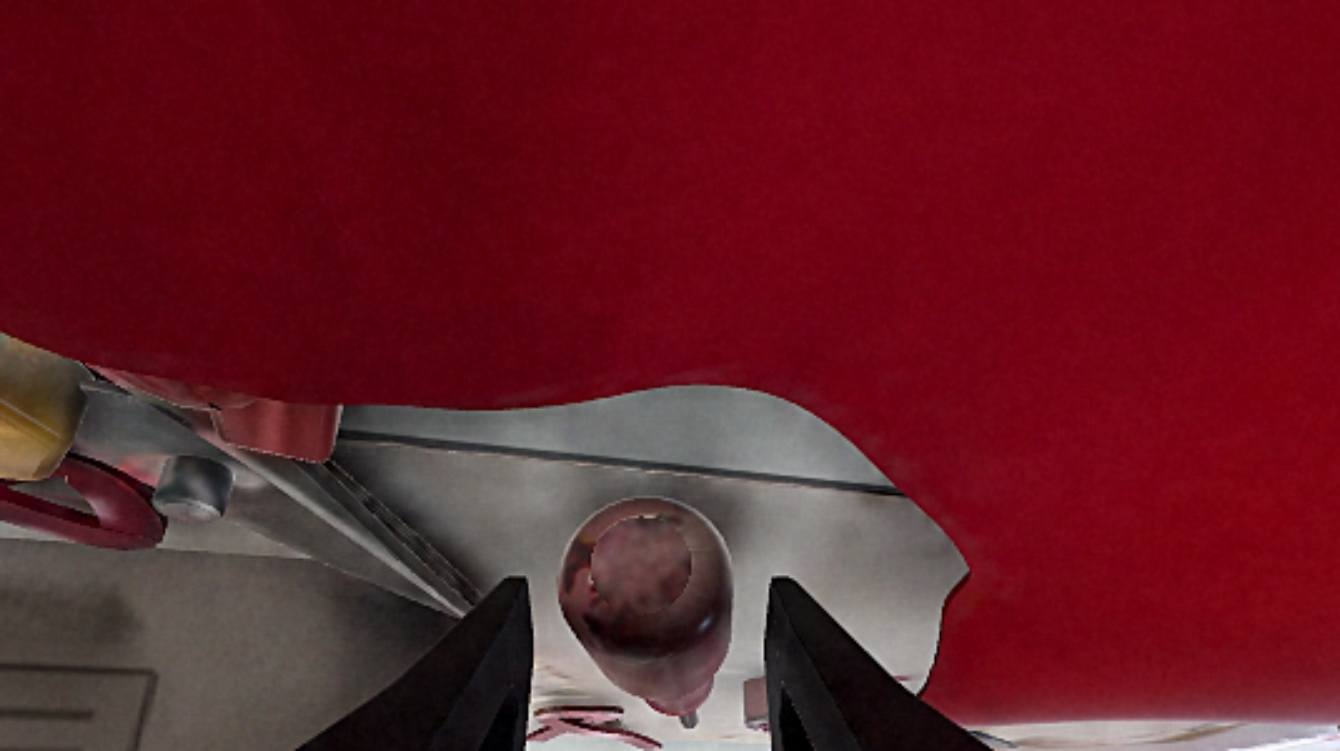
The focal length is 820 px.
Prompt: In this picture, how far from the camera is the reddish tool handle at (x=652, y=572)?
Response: Maybe 95 millimeters.

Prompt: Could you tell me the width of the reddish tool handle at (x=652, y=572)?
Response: 25 millimeters

